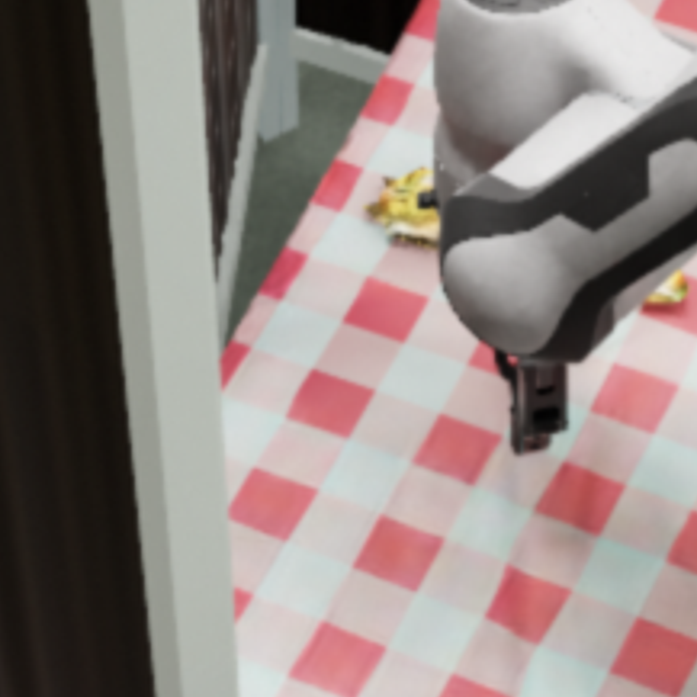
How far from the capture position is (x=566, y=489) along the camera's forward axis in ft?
6.049

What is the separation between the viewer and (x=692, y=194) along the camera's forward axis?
54.47 inches

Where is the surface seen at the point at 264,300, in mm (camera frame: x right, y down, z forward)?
(-51, -29, 1935)

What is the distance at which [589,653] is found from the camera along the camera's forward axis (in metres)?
1.773

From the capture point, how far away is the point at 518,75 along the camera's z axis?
154.3 cm

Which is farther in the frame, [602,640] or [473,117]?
[602,640]

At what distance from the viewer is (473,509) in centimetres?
183.6

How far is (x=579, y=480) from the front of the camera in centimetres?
184.8

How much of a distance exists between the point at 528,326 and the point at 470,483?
1.196ft

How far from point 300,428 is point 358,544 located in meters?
0.090

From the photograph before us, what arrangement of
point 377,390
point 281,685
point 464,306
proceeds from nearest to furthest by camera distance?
point 464,306 → point 281,685 → point 377,390

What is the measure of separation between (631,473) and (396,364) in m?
0.158

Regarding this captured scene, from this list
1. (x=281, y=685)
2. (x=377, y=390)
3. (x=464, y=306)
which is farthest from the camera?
(x=377, y=390)

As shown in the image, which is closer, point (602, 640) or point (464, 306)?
point (464, 306)

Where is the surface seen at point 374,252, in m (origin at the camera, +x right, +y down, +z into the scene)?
(0.016, -0.060, 1.959)

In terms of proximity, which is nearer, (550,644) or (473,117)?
(473,117)

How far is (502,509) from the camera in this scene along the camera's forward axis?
183.5 centimetres

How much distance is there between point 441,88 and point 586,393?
0.353m

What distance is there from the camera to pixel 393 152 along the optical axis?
6.596ft

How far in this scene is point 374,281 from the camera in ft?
6.378

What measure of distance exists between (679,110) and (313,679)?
0.517 metres

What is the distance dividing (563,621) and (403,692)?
102mm

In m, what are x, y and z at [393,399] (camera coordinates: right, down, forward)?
(0.027, 0.030, 1.886)
